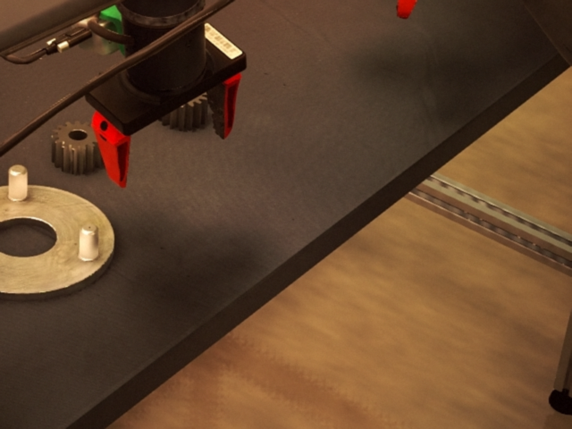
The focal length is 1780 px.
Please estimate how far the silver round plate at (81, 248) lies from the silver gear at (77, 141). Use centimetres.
About 13 cm
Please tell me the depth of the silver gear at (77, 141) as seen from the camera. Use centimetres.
About 143 cm
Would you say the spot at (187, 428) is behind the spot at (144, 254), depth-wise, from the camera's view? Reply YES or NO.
YES
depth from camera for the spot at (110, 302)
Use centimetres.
About 131 cm
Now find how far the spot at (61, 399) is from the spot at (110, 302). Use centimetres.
About 11 cm
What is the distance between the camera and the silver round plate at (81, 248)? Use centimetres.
About 133 cm
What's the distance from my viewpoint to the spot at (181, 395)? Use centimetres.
About 257 cm
